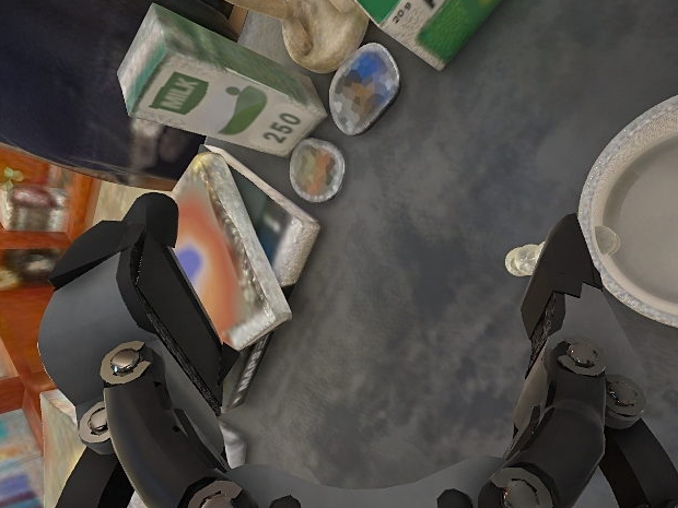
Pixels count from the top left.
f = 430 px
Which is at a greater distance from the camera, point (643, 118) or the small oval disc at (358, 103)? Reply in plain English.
The small oval disc at (358, 103), by depth.
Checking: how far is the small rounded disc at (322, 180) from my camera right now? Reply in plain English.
Approximately 35.0 cm.
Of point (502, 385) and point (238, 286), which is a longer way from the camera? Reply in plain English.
Point (238, 286) is the more distant one.
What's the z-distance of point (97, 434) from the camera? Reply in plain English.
About 8.3 cm.
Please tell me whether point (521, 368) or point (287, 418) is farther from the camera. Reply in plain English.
Point (287, 418) is further away.
